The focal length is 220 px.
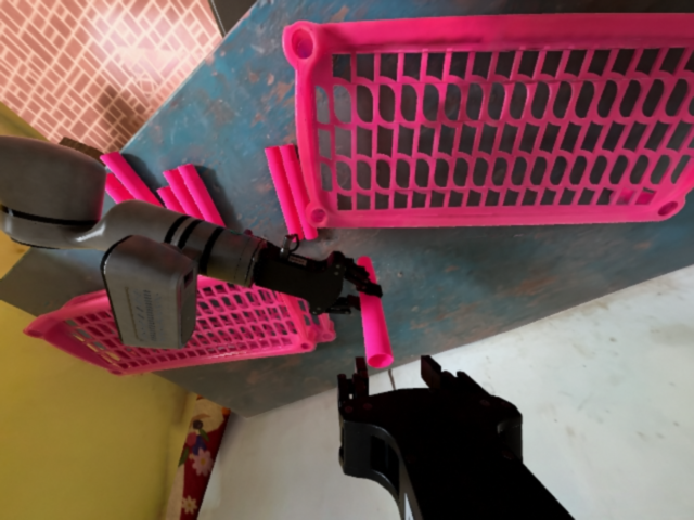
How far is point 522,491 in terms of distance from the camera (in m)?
0.069

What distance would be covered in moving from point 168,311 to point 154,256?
4.0 cm

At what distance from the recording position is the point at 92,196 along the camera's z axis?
208mm

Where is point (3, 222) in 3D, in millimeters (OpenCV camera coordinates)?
(-283, -31, 183)

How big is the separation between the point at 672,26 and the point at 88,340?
1165 millimetres

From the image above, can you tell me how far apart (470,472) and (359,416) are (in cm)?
4.6

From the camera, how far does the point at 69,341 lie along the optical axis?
1.773 ft

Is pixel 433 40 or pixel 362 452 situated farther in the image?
pixel 433 40

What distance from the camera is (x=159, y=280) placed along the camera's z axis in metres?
0.136

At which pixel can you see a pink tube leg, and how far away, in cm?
[371,310], 25.2 cm

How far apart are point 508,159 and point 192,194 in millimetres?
511

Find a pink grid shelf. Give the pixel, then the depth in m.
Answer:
(522,31), 0.265 m

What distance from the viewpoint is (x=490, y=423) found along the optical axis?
9.9cm

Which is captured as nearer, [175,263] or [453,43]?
[175,263]

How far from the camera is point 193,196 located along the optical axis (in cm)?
38.7

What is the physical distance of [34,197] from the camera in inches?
7.14

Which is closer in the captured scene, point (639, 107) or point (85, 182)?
point (85, 182)

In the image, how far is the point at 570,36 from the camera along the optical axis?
0.268 m

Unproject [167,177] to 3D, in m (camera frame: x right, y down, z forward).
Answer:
(-0.298, -0.138, 0.368)
